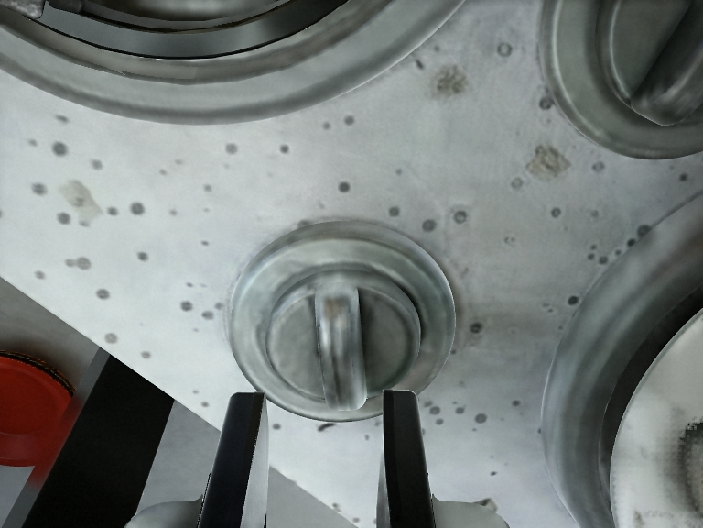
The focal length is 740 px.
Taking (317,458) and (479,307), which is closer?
(479,307)

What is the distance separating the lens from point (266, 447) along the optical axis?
0.466 feet

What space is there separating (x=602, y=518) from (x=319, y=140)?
121 mm

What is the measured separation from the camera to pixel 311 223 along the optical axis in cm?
16.5

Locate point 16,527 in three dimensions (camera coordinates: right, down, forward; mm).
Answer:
(-219, 172, 483)

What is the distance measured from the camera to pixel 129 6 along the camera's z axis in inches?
5.40

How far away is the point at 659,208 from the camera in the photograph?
16.3cm

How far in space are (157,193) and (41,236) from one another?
0.096ft

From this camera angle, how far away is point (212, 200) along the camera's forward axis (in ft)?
0.532

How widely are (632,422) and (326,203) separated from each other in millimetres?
79

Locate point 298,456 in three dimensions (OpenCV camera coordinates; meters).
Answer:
(-0.014, 0.051, 0.196)

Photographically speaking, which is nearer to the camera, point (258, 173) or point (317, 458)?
point (258, 173)

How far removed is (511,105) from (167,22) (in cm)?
7.0

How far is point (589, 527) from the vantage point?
192 millimetres

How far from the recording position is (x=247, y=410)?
0.134 m

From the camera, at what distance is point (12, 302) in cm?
83.3

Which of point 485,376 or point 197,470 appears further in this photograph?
point 197,470
